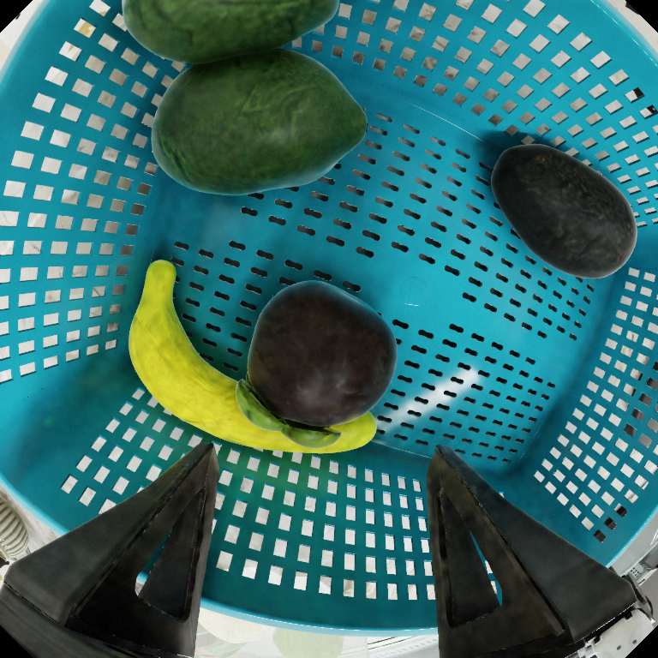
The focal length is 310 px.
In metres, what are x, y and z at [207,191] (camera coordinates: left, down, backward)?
(0.049, -0.055, -0.108)

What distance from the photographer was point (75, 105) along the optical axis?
62mm

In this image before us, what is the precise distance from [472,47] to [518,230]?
91 mm

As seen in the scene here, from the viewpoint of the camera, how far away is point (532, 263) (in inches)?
5.96

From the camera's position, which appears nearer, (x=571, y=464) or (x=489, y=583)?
(x=489, y=583)

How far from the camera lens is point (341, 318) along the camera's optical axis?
0.335ft

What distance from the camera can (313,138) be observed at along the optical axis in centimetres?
8.5

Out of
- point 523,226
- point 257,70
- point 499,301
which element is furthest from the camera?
point 499,301

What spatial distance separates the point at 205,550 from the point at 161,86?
0.615 ft

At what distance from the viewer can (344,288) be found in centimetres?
14.8

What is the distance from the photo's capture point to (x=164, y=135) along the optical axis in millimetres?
81

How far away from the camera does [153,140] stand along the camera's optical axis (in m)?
0.087

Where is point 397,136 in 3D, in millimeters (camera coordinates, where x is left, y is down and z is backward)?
(-35, -98, -131)

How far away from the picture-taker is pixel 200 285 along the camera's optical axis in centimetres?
15.3

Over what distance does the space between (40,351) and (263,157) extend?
12.4 cm

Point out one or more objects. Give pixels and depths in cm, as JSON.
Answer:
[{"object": "dark green fruit", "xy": [288, 126], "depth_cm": 8.0}, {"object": "turquoise plastic basket", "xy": [406, 290], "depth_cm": 14.8}, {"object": "dark purple mangosteen", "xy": [331, 331], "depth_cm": 10.0}, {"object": "black avocado", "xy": [576, 230], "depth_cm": 10.2}]

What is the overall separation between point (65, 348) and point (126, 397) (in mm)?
45

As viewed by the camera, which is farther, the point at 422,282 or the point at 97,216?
the point at 422,282
